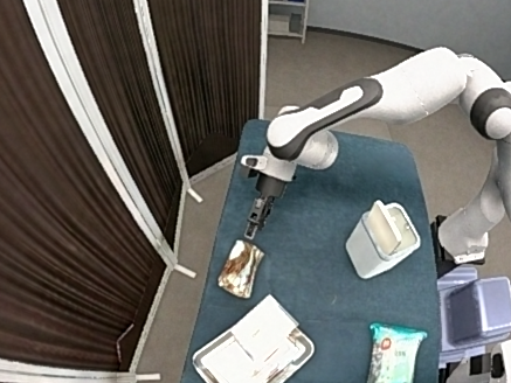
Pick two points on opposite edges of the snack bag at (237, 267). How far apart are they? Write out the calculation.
Actual span: about 8.2 cm
Opposite edges: (226, 262), (254, 275)
Span in the image = sqrt((254 - 226)^2 + (275 - 262)^2) = 31 px
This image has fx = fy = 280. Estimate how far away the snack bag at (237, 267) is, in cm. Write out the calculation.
Depth = focal length * actual span / span in the image = 280 * 8.2 / 31 = 74.1 cm
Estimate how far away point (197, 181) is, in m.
1.81
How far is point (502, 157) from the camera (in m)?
0.42
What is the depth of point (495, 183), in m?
0.53
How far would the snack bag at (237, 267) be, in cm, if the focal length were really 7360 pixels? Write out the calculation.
Depth = focal length * actual span / span in the image = 7360 * 8.2 / 31 = 1946.8 cm
